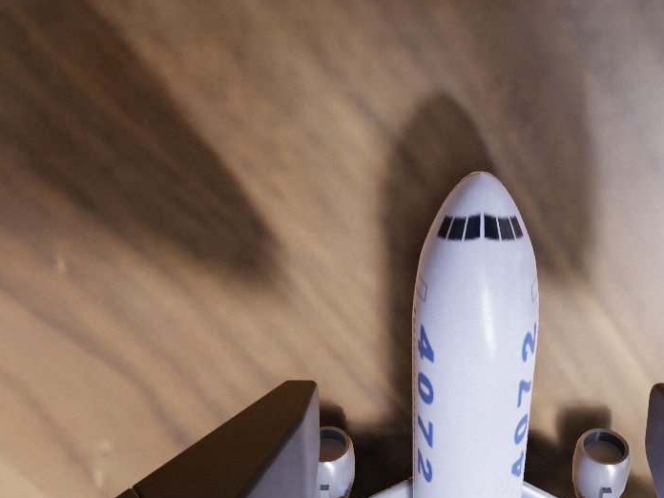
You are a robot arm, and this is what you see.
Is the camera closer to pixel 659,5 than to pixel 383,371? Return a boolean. True
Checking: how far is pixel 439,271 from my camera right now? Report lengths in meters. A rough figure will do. 0.10 m
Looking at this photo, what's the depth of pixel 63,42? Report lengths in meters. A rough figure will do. 0.11 m
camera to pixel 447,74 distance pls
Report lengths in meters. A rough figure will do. 0.10 m
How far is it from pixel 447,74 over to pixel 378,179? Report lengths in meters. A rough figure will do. 0.02 m
